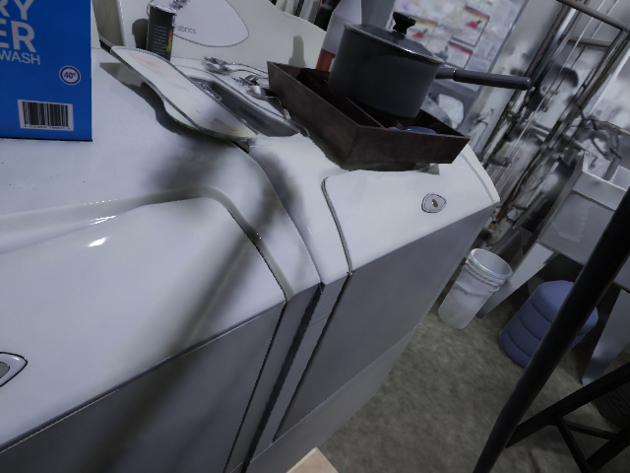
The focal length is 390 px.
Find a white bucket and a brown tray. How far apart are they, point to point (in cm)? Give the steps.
White bucket: at (481, 284), depth ≈ 174.8 cm
Brown tray: at (362, 136), depth ≈ 55.8 cm
Offset across the image ≈ 77.5 cm
Depth offset = 174.8 - 55.8 = 119.0 cm
Total distance = √(offset across the image² + depth offset²) = √(77.5² + 119.0²) = 142.0 cm
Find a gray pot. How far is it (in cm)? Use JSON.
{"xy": [393, 75], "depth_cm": 65.6}
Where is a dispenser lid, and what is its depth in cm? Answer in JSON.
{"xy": [214, 121], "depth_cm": 51.4}
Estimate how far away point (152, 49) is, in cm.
69.2
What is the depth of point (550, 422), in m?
1.301
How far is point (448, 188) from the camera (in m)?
0.782
